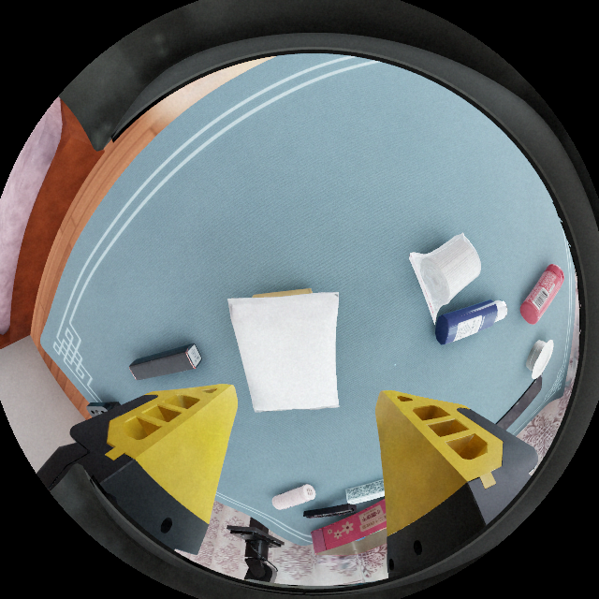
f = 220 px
estimated depth of the black elongated box @ x=188, y=361 = 6.2 inches
estimated 3D distance, the black smartphone @ x=518, y=408 to pixel x=91, y=220 = 27.4 inches
the white bandage roll @ x=449, y=275 depth value = 4.9 inches
3D dist the red cylindrical container @ x=533, y=305 to the dark blue bottle @ x=460, y=325 = 5.3 inches
